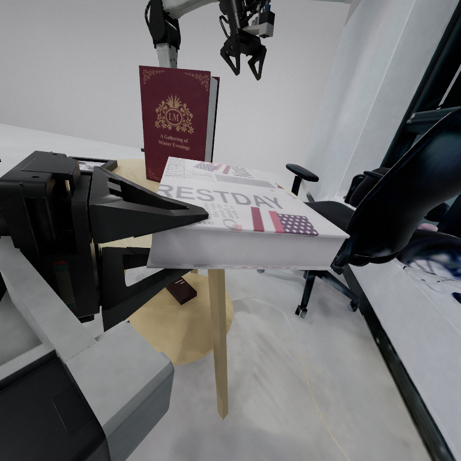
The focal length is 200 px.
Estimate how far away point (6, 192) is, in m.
0.071
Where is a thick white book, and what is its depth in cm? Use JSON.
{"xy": [245, 207], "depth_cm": 18.7}
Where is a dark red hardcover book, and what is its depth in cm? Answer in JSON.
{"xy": [189, 95], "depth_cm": 37.1}
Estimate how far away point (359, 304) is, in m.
1.151
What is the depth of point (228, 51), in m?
0.569
